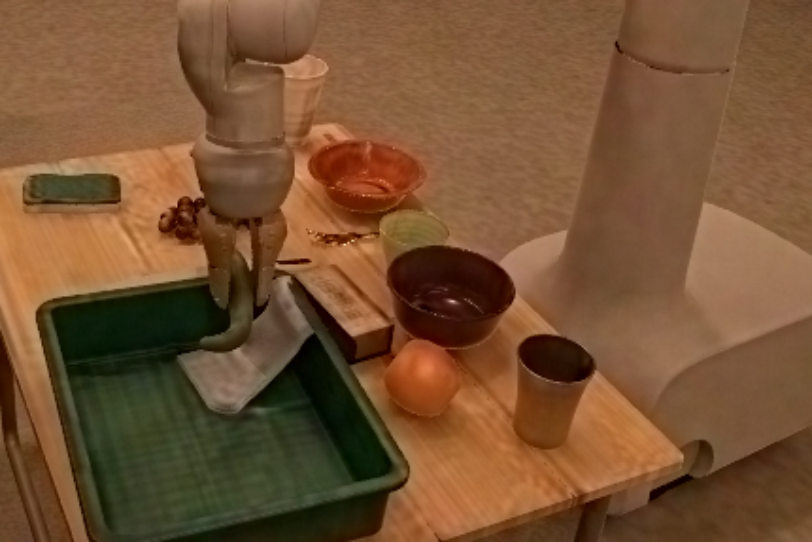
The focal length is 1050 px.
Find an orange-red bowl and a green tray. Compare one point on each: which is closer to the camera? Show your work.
Orange-red bowl: at (391, 180), depth ≈ 148.0 cm
Green tray: at (248, 478), depth ≈ 96.3 cm
Comparison: 96.3 < 148.0
Closer to the camera: green tray
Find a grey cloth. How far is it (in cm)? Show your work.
Position in the image: (272, 333)
Opposite edges: (198, 391), (300, 311)
Span in the image = √((300 − 198)² + (391 − 311)²) = 130 px
True span ≈ 12.9 cm
Distance = focal length × true span ÷ span in the image = 1050 × 12.9 ÷ 130 = 104.2 cm
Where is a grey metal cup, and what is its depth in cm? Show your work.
Position in the image: (541, 397)
Opposite edges: (550, 449), (558, 334)
Span in the image = √((558 − 550)² + (449 − 334)²) = 115 px
True span ≈ 11.3 cm
Distance = focal length × true span ÷ span in the image = 1050 × 11.3 ÷ 115 = 103.2 cm
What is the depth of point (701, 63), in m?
1.31
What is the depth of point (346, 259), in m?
1.31
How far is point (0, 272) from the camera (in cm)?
122.1
